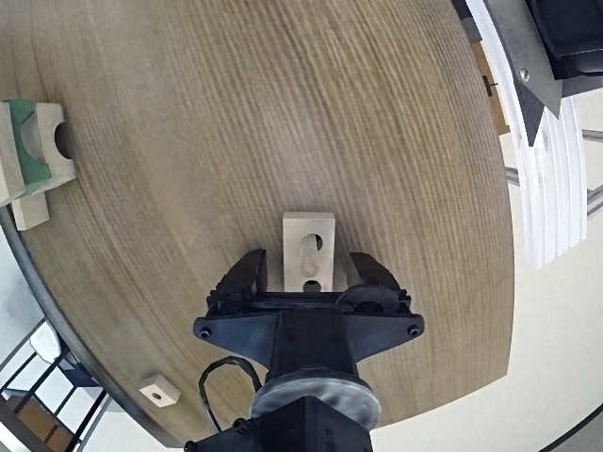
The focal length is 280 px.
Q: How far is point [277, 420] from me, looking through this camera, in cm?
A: 6.1 centimetres
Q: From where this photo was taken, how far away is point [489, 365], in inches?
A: 8.6 inches
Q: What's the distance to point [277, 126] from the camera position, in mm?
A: 156 millimetres
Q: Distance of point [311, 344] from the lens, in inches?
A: 3.6 inches
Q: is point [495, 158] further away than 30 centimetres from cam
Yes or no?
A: No
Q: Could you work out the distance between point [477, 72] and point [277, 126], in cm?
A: 13.6 centimetres
